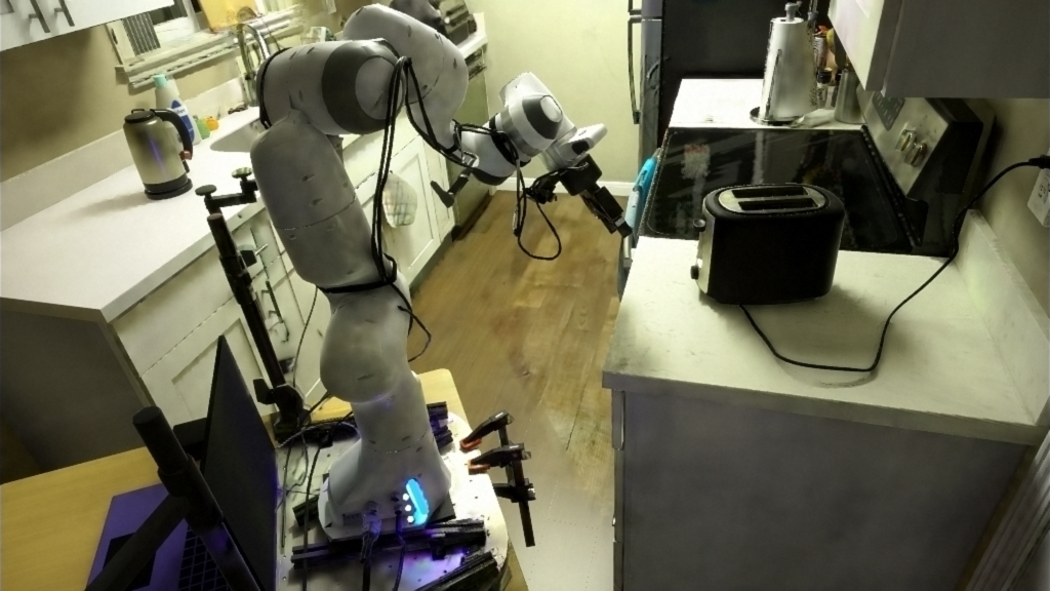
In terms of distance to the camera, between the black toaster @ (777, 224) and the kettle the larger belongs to the kettle.
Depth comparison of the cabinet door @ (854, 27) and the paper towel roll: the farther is the paper towel roll.
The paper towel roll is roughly 0.15 meters across.
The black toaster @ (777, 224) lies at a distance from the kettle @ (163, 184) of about 1.69 meters.
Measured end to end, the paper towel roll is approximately 0.28 meters.
